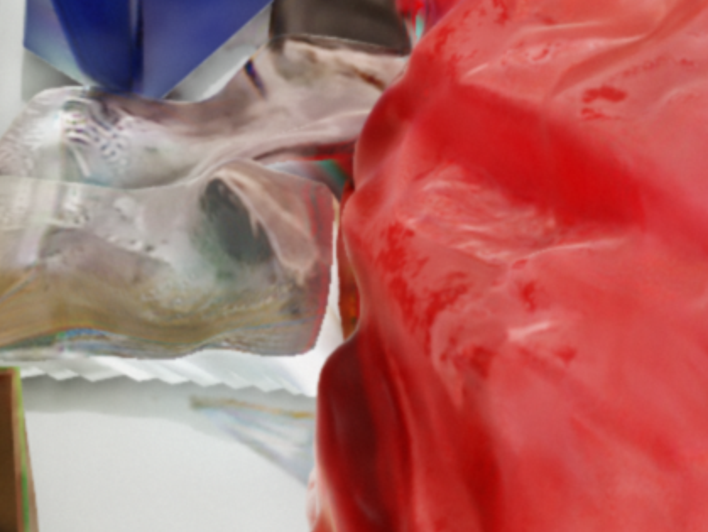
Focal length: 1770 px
Q: Pixel (193, 313) or pixel (668, 311): which one is farther away from the camera? Answer in a sentence.
A: The more distant is pixel (193, 313).
Q: Which one is more in the foreground, pixel (632, 81) or the crumpled plastic wrap located at (261, 260)? Answer in a sentence.
A: Pixel (632, 81) is closer.
Q: How much farther away does pixel (467, 29) sit than pixel (683, 127) (centimetres)? No need to be exact. Answer in a sentence.
A: Pixel (467, 29) sits 8 centimetres further back.
Q: depth of pixel (656, 156)
Answer in centimetres. No need to be exact. Answer in a sentence.
A: It's 48 centimetres away.
Q: Could you estimate how far pixel (239, 477) is from the camera (centimetres)? No need to be exact. Tell me briefly.
A: 62 centimetres, roughly.
